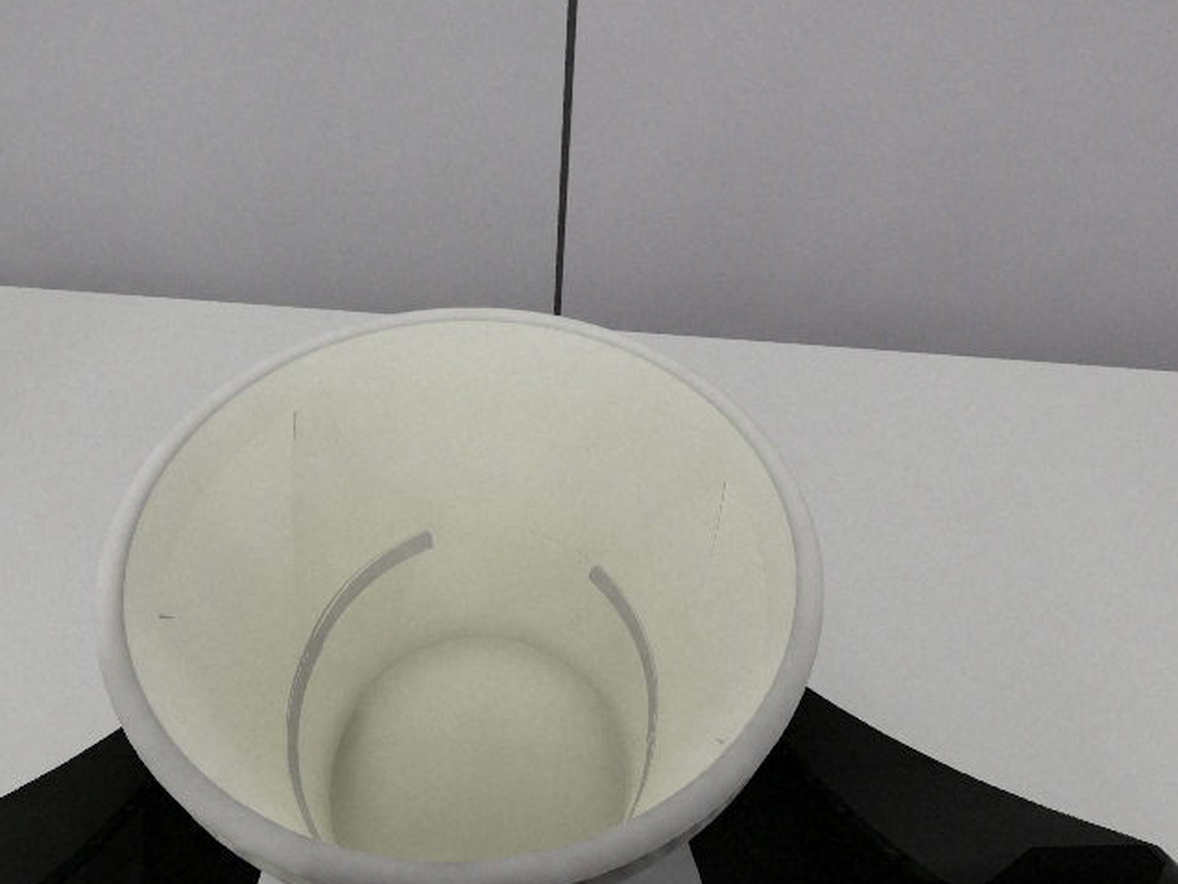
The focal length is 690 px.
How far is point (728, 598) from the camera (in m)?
0.083
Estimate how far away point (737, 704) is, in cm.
6.8
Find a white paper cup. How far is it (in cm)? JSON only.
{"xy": [554, 541], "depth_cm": 12.1}
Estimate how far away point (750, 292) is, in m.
0.328
